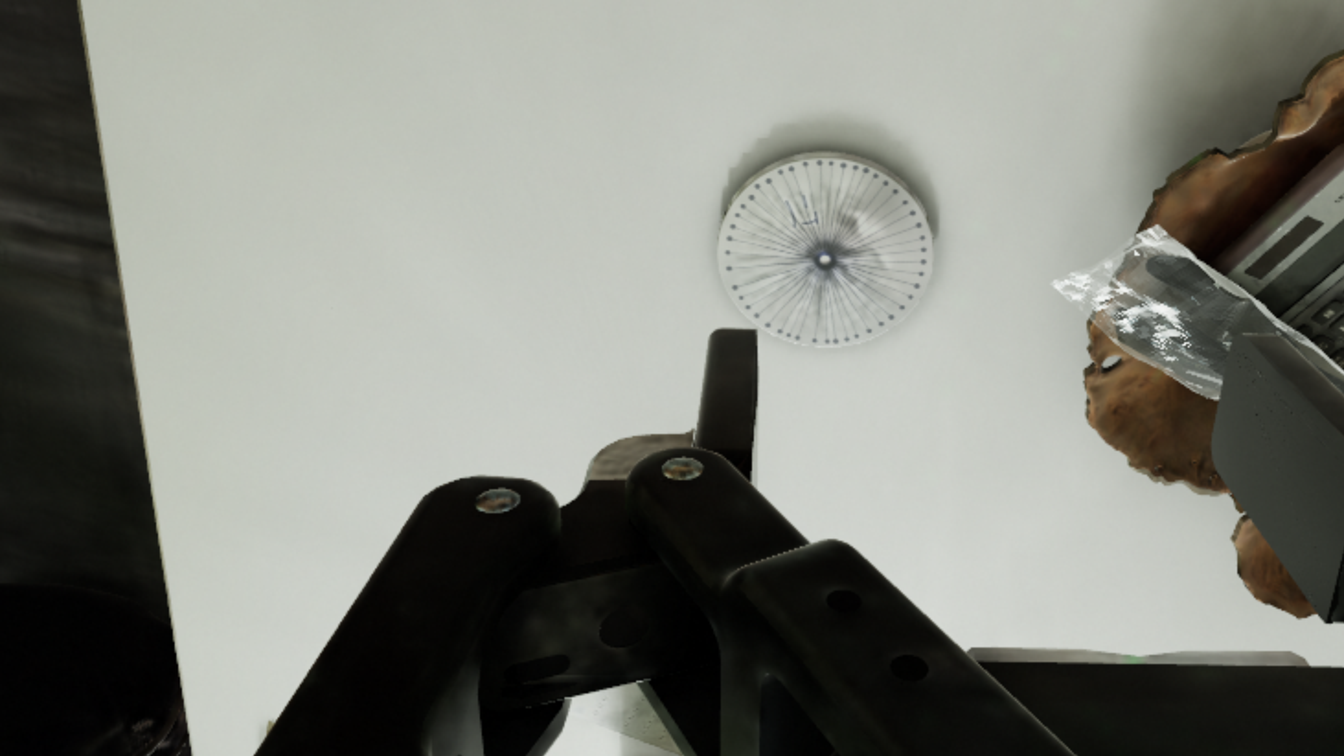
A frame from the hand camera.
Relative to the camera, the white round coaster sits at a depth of 52.6cm.
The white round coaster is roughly 10.2cm across.
